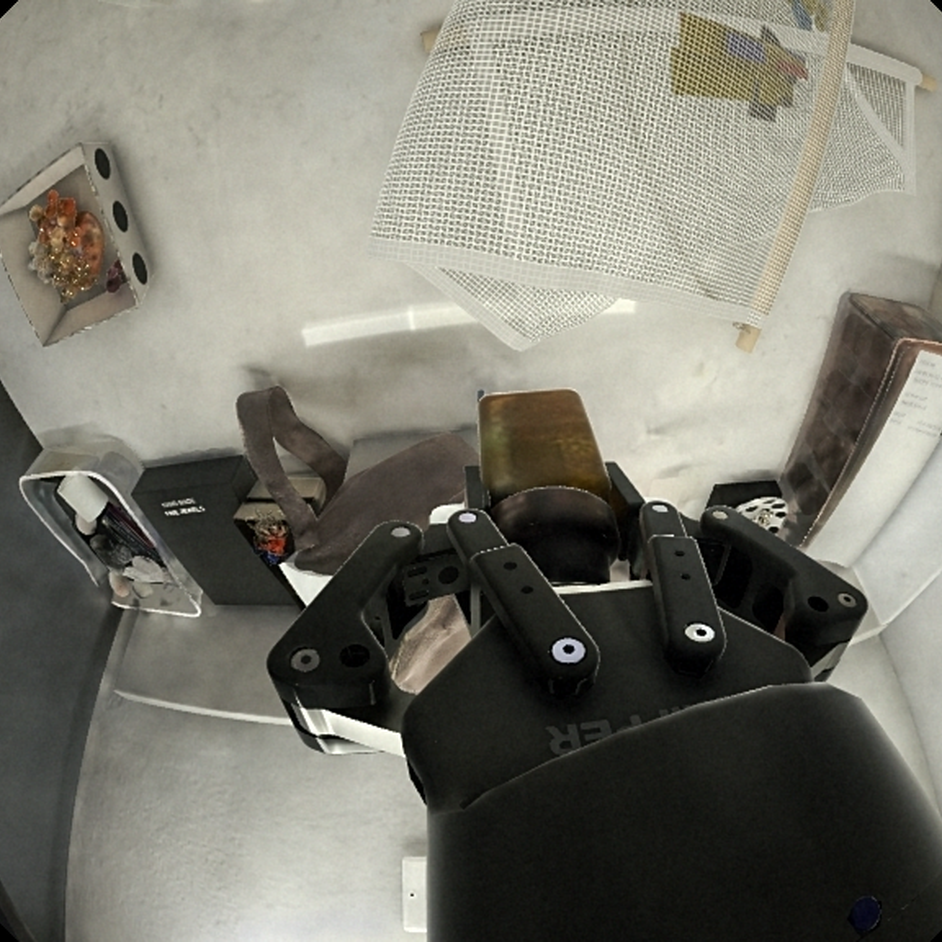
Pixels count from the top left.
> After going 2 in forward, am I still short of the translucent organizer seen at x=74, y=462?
Yes
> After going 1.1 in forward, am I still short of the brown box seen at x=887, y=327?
Yes
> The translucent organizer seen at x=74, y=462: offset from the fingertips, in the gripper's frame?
36.0 cm left, 3.1 cm down, 11.8 cm forward
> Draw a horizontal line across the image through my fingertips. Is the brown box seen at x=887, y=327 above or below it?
Above
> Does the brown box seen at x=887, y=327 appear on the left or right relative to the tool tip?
Right
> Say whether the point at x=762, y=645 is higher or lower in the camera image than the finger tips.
Lower
